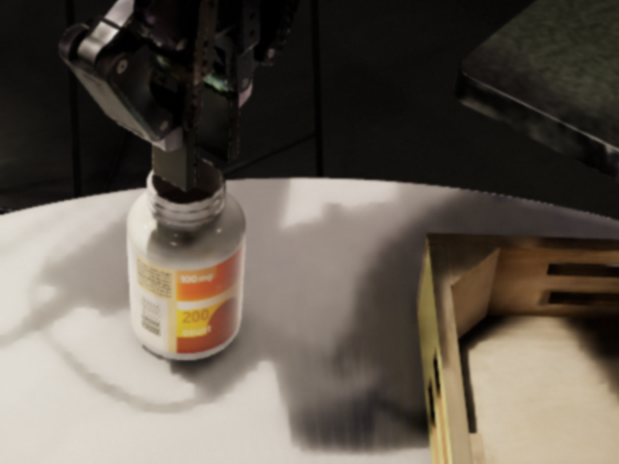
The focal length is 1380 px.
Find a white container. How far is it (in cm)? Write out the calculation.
Location: (192, 234)
Endpoints: (128, 258), (244, 258)
Apparent size = 244 − 128 = 116 px
Real size ≈ 5.5 cm
Depth = focal length × real size / apparent size = 1380 × 5.5 / 116 = 65.4 cm
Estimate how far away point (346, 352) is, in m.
0.697
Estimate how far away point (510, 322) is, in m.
0.718
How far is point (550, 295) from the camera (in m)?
0.720
